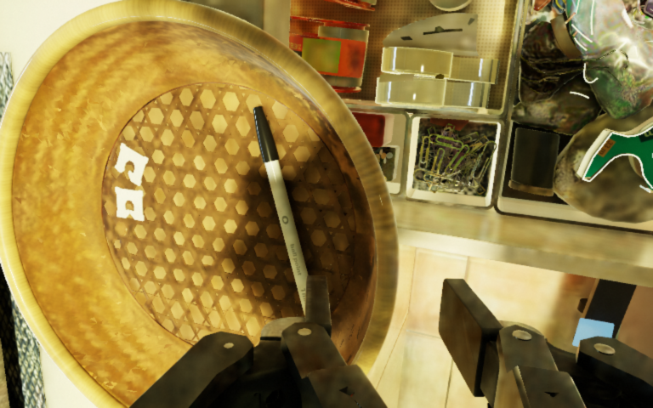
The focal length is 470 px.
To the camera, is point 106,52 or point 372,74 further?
point 372,74

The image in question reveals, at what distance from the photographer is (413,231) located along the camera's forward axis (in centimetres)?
33.4

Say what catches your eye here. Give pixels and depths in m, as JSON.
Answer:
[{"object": "pen", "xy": [282, 209], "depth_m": 0.267}, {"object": "open wooden drawer", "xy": [622, 263], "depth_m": 0.295}, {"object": "black block", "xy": [532, 143], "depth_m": 0.375}, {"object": "clear tape dispenser", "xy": [411, 42], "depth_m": 0.369}]

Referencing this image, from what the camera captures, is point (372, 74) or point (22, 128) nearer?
point (22, 128)

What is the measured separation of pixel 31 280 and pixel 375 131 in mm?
285

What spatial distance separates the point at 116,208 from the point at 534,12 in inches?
13.95

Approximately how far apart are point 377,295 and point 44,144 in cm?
22.3

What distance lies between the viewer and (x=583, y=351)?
0.380 ft

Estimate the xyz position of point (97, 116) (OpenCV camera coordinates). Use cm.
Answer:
(-14.3, -5.5, 29.5)

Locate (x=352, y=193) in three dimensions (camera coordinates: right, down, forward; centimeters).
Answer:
(1.4, -0.6, 25.8)

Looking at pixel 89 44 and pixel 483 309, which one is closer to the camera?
pixel 483 309

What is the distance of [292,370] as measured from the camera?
0.350 ft

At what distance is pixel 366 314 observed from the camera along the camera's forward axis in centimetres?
24.6

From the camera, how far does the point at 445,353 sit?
127.0 centimetres

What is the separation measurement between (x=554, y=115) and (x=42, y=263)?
388 mm

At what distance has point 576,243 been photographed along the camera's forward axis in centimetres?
32.8

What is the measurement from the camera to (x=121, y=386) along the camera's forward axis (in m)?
0.305

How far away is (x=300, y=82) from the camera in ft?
0.670
